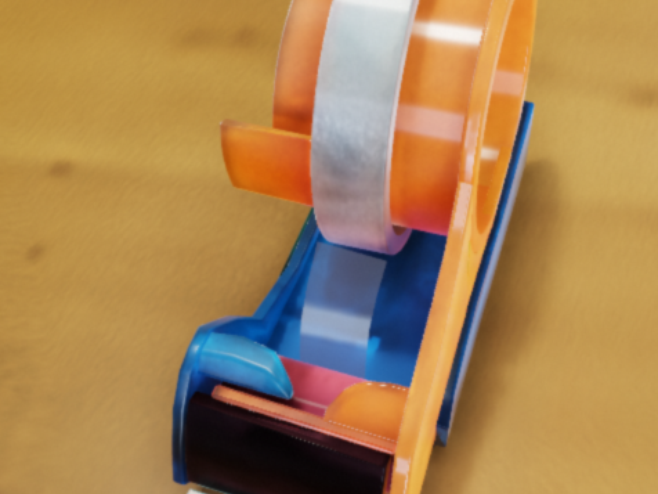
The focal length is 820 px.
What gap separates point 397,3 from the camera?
0.571 ft

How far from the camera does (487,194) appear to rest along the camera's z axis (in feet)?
0.781

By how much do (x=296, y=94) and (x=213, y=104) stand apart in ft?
0.387

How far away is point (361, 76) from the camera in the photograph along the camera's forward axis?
17.5cm

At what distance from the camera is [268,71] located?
1.027ft

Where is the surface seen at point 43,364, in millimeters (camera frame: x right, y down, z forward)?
(-83, 34, 249)

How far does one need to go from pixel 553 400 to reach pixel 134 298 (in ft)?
0.426

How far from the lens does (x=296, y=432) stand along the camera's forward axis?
0.619 feet

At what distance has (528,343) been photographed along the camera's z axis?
23.8 centimetres

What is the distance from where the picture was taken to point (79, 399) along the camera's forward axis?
24.2 cm

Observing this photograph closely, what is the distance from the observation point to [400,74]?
176 mm

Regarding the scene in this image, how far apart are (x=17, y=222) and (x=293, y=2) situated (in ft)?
0.452

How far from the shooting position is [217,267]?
0.263 metres

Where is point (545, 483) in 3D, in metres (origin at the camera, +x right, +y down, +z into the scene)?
(0.057, 0.062, 0.214)

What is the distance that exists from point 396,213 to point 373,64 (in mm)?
45

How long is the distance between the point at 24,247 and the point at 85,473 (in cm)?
8.3

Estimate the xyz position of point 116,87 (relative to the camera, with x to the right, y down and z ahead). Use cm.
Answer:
(-7.9, -6.0, 31.4)

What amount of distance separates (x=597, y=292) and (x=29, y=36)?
24.2 centimetres
